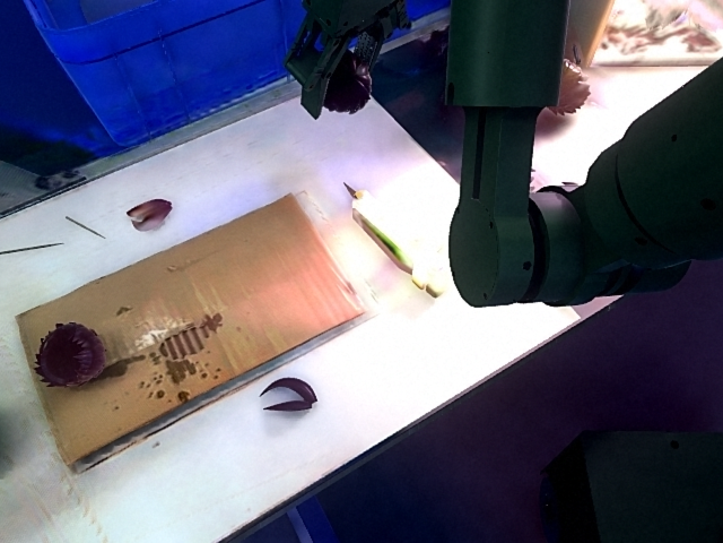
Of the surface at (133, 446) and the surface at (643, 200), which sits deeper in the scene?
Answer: the surface at (133, 446)
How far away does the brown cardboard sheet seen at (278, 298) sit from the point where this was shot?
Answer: 576 mm
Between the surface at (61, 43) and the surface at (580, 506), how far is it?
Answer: 970 mm
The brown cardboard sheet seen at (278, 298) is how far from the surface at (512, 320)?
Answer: 231 mm
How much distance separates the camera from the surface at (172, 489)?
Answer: 488 mm
